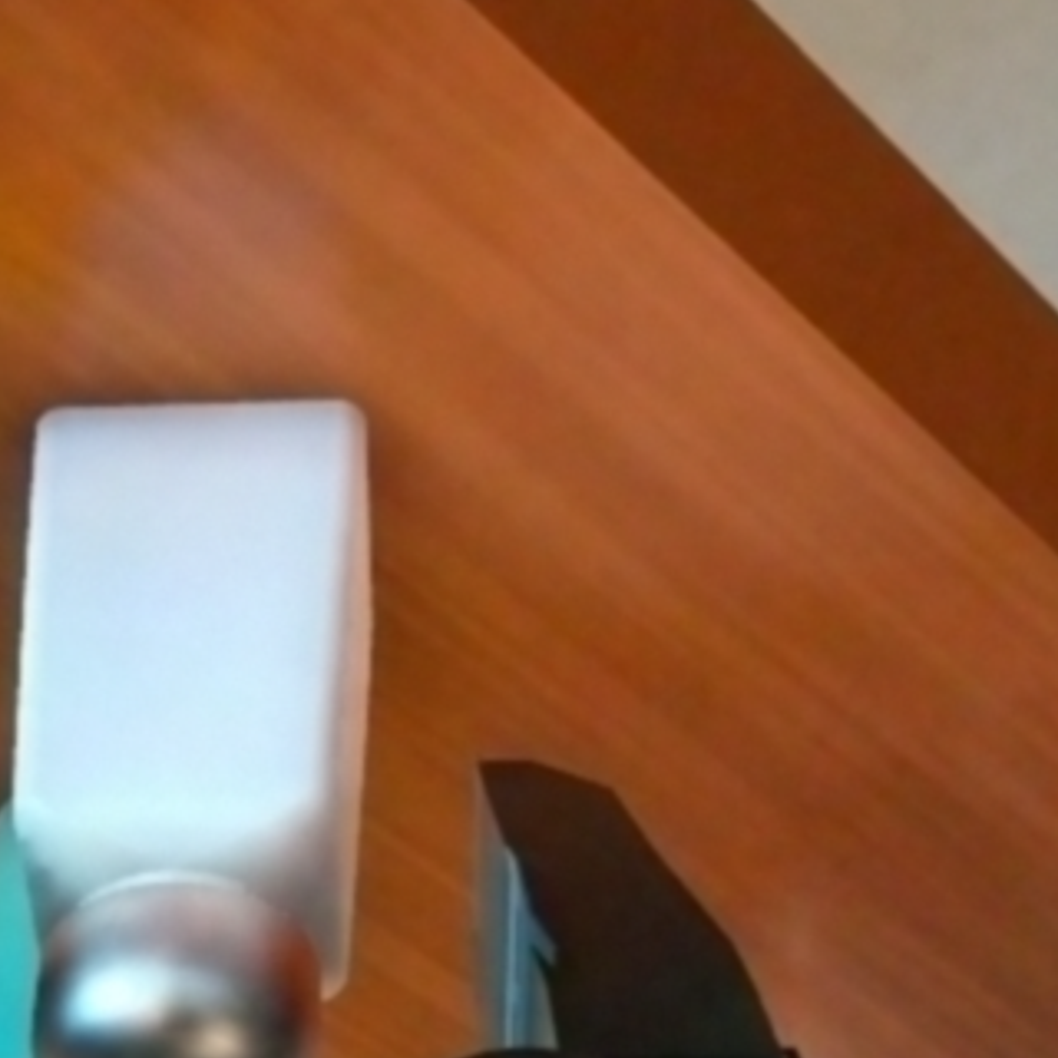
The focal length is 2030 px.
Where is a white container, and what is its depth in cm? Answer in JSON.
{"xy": [176, 514], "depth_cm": 20.7}
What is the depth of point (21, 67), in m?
0.197
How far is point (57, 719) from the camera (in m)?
0.187
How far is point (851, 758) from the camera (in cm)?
25.1
